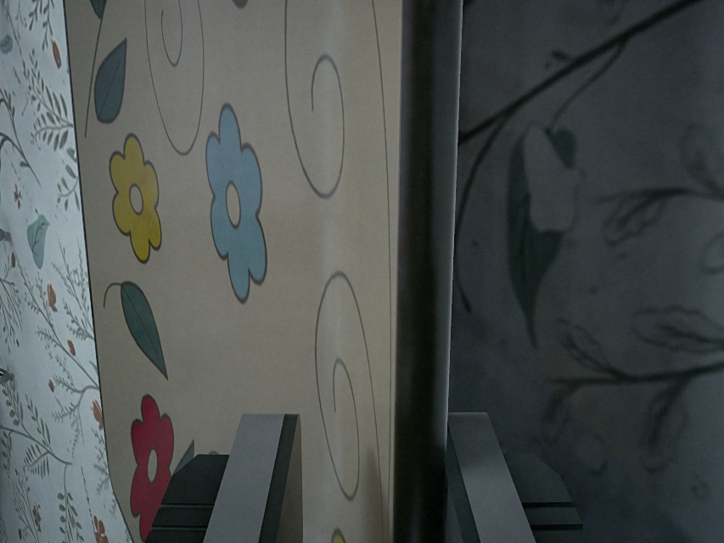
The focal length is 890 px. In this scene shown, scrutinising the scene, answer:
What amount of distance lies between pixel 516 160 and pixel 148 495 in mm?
171

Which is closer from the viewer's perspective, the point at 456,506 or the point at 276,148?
the point at 456,506

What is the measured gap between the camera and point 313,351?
0.144 m

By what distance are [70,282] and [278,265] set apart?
20.9 centimetres

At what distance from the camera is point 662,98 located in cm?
11.8

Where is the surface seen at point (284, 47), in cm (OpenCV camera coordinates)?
(-1.2, -3.5, 13.9)

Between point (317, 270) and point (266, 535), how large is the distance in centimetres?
6.2

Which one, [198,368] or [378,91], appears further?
[198,368]

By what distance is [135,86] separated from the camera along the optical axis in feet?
0.759

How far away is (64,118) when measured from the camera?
1.022ft

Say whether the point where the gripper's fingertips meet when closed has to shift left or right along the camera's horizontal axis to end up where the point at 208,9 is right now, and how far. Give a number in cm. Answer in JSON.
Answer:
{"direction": "left", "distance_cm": 3.0}

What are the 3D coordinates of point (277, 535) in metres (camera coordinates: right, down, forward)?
(-0.008, 0.024, 0.082)

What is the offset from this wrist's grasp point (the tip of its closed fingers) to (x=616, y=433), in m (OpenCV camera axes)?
(0.038, -0.004, 0.030)

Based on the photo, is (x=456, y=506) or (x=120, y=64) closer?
(x=456, y=506)

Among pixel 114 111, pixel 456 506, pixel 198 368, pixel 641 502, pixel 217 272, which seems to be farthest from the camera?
pixel 114 111

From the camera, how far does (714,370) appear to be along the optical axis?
11.9cm

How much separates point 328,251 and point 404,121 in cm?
5.1

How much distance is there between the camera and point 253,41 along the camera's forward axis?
0.151m

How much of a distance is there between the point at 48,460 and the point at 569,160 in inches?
13.74

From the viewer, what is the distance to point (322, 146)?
0.129m

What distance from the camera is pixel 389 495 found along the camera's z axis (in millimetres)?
98

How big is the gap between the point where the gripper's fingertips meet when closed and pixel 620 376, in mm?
48

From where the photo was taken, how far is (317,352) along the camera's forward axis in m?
0.143

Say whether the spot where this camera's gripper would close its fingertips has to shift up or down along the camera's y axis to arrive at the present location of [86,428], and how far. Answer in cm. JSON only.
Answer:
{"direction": "down", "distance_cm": 3.5}

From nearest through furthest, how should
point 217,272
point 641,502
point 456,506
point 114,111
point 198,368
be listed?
1. point 456,506
2. point 641,502
3. point 217,272
4. point 198,368
5. point 114,111

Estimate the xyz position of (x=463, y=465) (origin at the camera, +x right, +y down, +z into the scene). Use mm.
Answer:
(11, 20, 94)

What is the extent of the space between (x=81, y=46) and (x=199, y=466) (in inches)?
7.21
